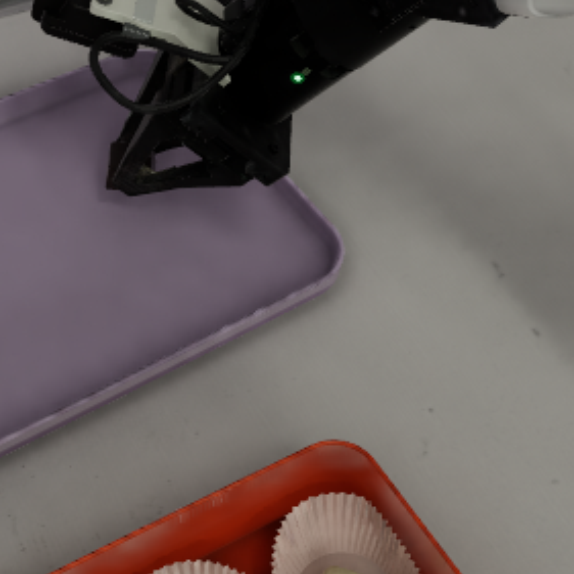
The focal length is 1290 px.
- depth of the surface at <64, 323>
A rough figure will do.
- Its depth is about 69 cm.
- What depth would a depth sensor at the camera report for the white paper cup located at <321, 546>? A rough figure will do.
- Estimated at 61 cm.
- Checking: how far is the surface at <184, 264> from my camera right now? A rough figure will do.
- The camera is 72 cm from the surface at <184, 264>.
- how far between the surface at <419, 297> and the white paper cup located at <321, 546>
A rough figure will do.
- roughly 17 cm
